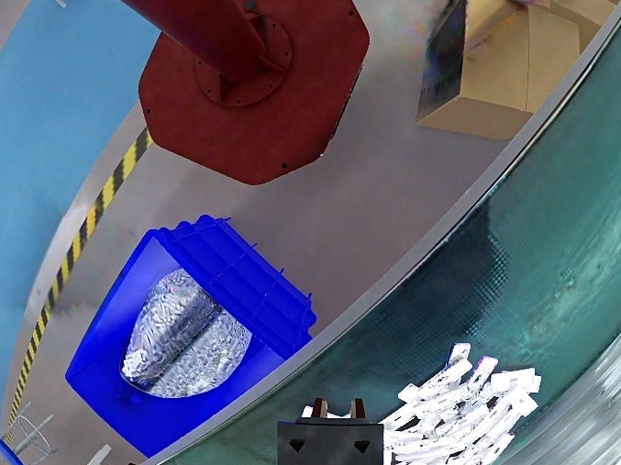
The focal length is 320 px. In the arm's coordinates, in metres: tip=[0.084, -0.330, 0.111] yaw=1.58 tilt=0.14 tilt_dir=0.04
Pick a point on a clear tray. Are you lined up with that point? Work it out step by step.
Clear tray: pixel (606, 386)
Spot straight below the gripper: (339, 385)
Gap right in the picture: about 0.193 m
Gap up in the picture: about -0.022 m
Picture right, in the arm's axes = (cos(yaw), sin(yaw)) = (cos(1.58), sin(1.58)) = (-0.009, 1.000)
Picture up, in the arm's axes = (-sin(yaw), cos(yaw)) = (-1.000, -0.009)
Move = gap right * picture right + gap up * picture up = 0.193 * (-0.009, 1.000) + (-0.022) * (-1.000, -0.009) = (0.020, 0.193) m
Target = tip + move = (0.084, -0.330) + (0.020, 0.193) = (0.104, -0.137) m
Distance to move = sqrt(0.020^2 + 0.193^2) = 0.194 m
Lined up (within 0.02 m)? 0.194 >= 0.02, so no
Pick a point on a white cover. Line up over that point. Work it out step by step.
White cover: pixel (502, 402)
Spot straight below the gripper: (339, 385)
Gap right in the picture: about 0.108 m
Gap up in the picture: about -0.023 m
Picture right, in the arm's axes = (cos(yaw), sin(yaw)) = (cos(1.58), sin(1.58)) = (-0.009, 1.000)
Picture up, in the arm's axes = (-sin(yaw), cos(yaw)) = (-1.000, -0.009)
Move = gap right * picture right + gap up * picture up = 0.108 * (-0.009, 1.000) + (-0.023) * (-1.000, -0.009) = (0.022, 0.108) m
Target = tip + move = (0.084, -0.330) + (0.022, 0.108) = (0.106, -0.222) m
Distance to move = sqrt(0.022^2 + 0.108^2) = 0.110 m
Lined up to begin with (within 0.02 m)? 0.110 >= 0.02, so no
